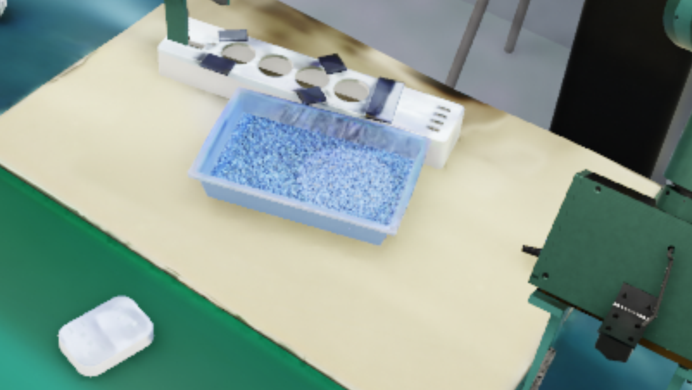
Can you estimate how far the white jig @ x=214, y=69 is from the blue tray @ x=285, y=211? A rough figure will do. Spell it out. Twenty-one centimetres.
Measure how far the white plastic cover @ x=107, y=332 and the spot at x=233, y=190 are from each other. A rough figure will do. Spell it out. Twenty-one centimetres.
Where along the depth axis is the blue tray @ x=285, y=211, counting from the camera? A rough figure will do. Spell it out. One hundred twenty-six centimetres.
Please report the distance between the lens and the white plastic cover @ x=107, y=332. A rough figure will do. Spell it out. One hundred fourteen centimetres.
